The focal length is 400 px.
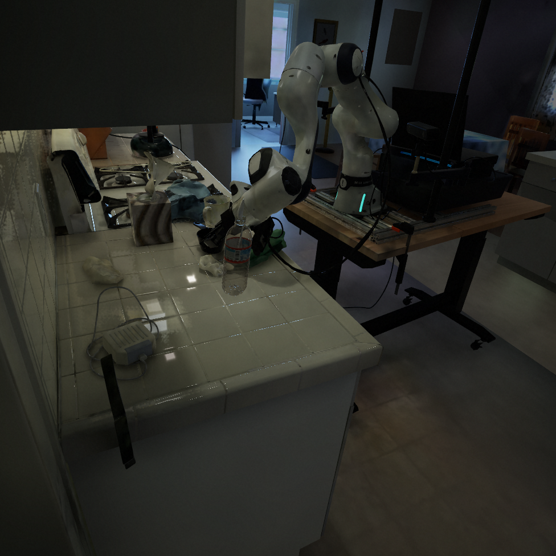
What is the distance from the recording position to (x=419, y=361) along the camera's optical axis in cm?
220.4

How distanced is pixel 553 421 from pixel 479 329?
0.572m

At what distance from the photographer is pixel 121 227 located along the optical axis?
131.3cm

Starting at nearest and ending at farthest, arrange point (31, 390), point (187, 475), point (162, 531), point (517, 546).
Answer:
point (31, 390), point (187, 475), point (162, 531), point (517, 546)

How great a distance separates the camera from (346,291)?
109.44 inches

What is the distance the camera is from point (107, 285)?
0.981 meters

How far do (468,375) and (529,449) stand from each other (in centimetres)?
45.1

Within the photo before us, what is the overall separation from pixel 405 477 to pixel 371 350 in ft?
3.414

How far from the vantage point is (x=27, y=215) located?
70.3 cm

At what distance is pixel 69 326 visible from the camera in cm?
83.4

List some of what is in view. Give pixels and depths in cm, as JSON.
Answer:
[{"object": "white charger", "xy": [144, 340], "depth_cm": 75.9}, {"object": "stove grate", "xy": [109, 200], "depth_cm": 146.9}, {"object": "striped tissue box", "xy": [143, 225], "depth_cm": 114.3}, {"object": "clear water bottle", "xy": [234, 276], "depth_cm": 94.6}, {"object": "charger cable", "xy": [89, 345], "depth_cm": 78.1}]

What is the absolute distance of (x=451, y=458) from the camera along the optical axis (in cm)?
168.5

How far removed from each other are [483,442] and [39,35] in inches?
80.33

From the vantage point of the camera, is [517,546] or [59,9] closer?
[59,9]

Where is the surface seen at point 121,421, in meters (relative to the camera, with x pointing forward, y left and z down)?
(0.546, 0.216, 0.198)

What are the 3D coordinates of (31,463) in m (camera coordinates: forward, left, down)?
(0.441, 0.275, 0.208)

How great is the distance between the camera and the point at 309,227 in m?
1.632

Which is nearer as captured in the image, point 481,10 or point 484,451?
point 481,10
